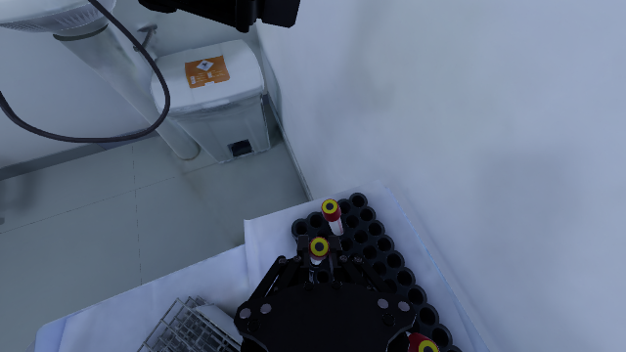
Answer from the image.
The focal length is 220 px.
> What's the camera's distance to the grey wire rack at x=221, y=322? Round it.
Relative to the camera, the grey wire rack at x=221, y=322 sits at a depth of 7 inches.
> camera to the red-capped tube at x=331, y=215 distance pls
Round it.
The image puts the red-capped tube at x=331, y=215 at a depth of 7 inches.
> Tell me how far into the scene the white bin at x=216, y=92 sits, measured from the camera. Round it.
The white bin at x=216, y=92 is at a depth of 30 inches.
